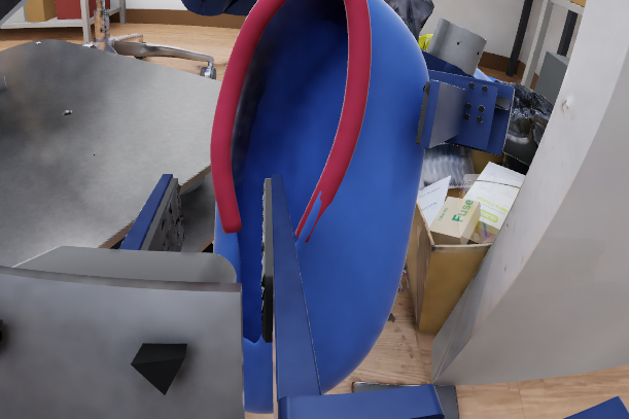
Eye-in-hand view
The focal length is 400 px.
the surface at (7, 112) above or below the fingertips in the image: Above.
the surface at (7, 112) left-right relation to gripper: Left.
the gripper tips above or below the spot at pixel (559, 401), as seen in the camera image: Above.
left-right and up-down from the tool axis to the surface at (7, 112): Left by 286 mm, down by 39 mm.
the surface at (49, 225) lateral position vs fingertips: Left by 139 mm.
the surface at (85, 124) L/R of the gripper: Left.
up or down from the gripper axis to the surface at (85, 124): Down.
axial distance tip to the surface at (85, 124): 239 mm.
